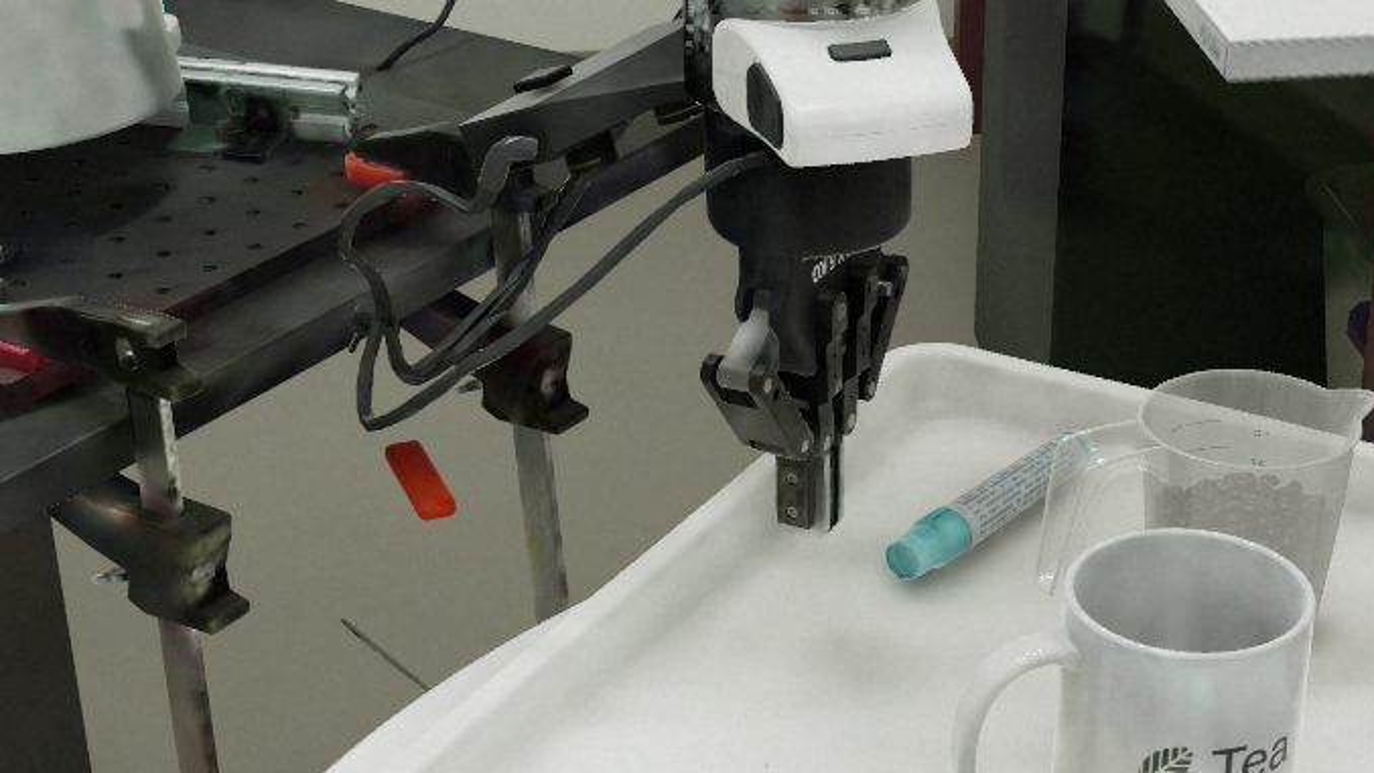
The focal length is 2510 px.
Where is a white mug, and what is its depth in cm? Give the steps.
Position in the image: (1172, 729)
Edge pixels: (966, 682), (1302, 720)
Span in the image = √((1302 - 966)² + (720 - 682)²) = 338 px
Physical span ≈ 11.0 cm
Distance = focal length × physical span / span in the image = 2510 × 11.0 / 338 = 81.7 cm
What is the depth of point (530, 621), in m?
2.37
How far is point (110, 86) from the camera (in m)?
1.02
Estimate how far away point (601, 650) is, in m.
0.94
